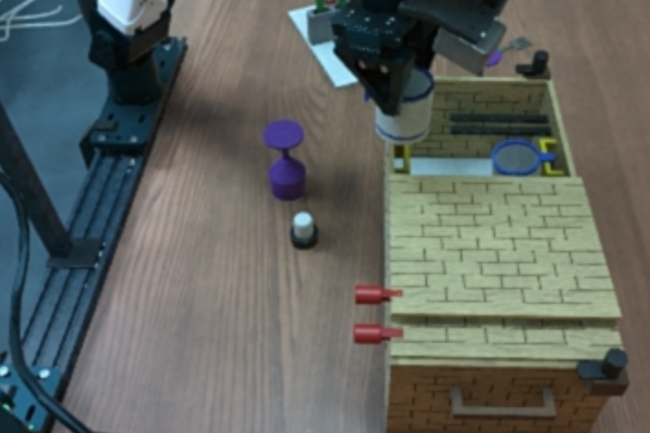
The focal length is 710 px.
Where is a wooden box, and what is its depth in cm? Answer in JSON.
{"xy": [474, 336], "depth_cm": 58.4}
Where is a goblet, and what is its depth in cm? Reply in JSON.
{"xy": [282, 188], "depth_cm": 85.1}
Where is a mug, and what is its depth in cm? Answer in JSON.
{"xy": [420, 115], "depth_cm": 63.5}
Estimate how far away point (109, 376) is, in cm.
70.9
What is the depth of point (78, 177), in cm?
189.6
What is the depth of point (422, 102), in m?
0.624
